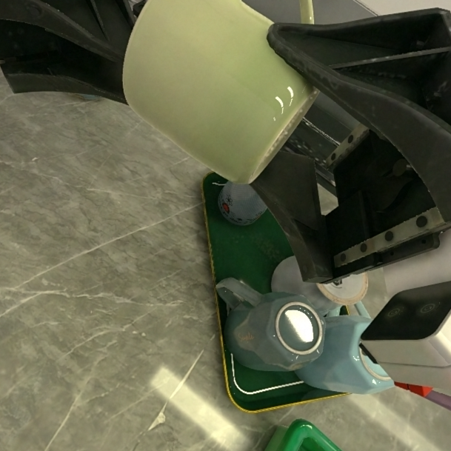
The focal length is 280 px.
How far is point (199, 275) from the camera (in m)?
0.380
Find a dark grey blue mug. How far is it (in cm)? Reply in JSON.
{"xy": [293, 339], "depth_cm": 25.8}
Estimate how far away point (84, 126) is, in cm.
42.7
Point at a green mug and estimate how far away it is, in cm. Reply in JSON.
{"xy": [204, 105], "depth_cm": 14.4}
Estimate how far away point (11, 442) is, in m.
0.278
